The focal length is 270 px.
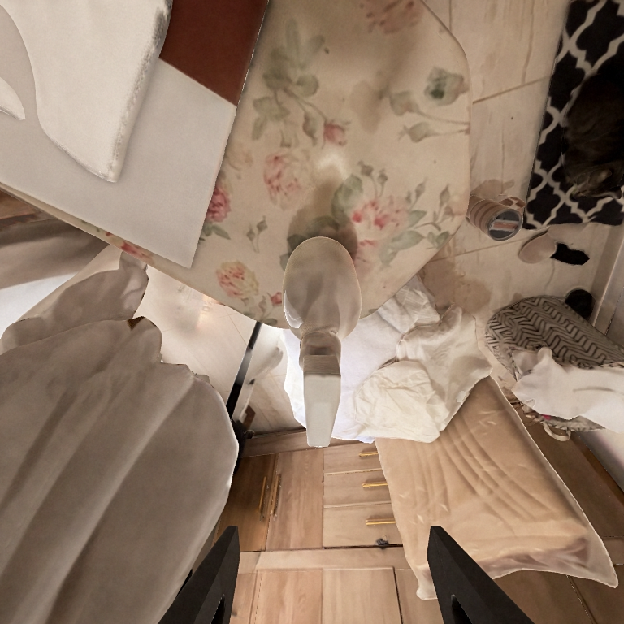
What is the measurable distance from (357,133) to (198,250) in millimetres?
224

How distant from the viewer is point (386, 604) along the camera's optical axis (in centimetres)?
119.8

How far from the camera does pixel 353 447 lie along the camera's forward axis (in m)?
1.803

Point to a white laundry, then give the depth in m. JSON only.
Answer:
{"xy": [573, 392], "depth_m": 1.027}

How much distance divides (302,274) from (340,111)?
15.6cm

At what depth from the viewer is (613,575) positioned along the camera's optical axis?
0.526 m

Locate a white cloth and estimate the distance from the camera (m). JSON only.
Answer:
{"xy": [161, 171], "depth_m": 0.285}

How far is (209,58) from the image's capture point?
230 millimetres

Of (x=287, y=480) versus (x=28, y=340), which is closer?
(x=28, y=340)

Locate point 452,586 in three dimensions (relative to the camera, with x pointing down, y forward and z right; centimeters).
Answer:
(7.4, 7.2, 3.8)

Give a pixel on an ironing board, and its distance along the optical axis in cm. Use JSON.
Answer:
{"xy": [361, 168], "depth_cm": 27.5}

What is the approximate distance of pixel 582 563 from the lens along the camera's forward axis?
0.535m

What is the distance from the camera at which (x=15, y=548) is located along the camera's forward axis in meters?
0.205

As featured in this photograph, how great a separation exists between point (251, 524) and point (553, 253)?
7.075ft

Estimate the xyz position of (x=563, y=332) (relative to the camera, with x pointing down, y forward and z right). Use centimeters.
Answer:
(8.9, 116.4, 108.4)

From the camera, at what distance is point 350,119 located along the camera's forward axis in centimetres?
25.2

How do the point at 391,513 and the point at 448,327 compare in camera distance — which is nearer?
the point at 448,327

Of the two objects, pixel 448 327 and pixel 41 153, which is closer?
pixel 41 153

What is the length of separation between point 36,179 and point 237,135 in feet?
0.767

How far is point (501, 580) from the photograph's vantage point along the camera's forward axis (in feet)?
3.780
